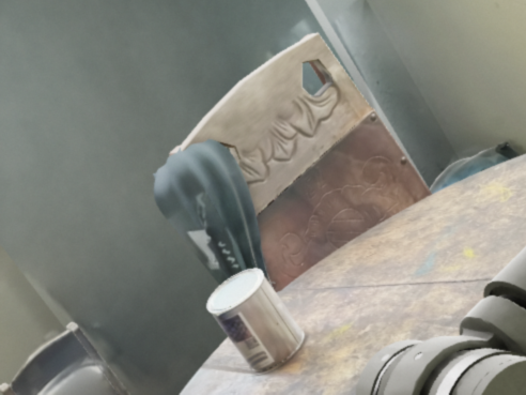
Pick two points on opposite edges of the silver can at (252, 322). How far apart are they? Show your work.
True span ≈ 9.8 cm
Endpoints: (229, 339), (282, 302)
Span in the image = sqrt((282 - 229)^2 + (339 - 302)^2) = 65 px
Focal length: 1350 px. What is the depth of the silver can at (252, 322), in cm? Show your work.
Depth = focal length * true span / span in the image = 1350 * 9.8 / 65 = 203.5 cm
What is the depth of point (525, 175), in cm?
221.1
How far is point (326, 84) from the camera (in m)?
2.551
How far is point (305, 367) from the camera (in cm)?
204.6
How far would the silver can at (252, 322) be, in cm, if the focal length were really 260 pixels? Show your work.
Depth = focal length * true span / span in the image = 260 * 9.8 / 65 = 39.2 cm
